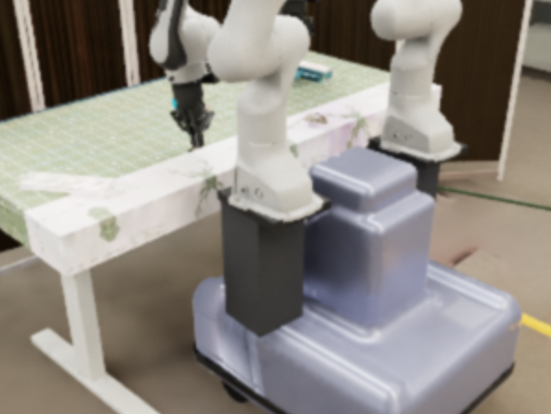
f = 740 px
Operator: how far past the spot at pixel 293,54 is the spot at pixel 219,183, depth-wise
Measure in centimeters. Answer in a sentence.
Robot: I'd say 28 cm.
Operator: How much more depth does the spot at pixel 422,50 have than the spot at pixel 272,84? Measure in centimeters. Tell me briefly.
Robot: Approximately 28 cm.
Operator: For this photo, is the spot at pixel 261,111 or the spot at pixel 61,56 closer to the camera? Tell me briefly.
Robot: Looks like the spot at pixel 261,111.
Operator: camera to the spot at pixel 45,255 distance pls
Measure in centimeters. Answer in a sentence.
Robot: The camera is 166 cm from the spot at pixel 45,255.
